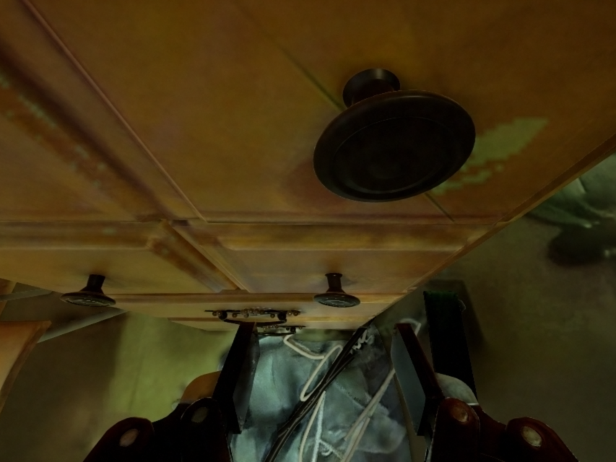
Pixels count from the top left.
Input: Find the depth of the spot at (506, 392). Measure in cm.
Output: 58
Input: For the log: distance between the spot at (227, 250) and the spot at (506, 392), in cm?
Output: 75
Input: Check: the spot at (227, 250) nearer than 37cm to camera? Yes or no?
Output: Yes.
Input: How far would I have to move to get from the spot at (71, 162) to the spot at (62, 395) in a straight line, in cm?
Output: 80
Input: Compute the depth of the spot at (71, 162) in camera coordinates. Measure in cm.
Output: 9
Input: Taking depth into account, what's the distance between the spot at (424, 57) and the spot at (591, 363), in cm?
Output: 92
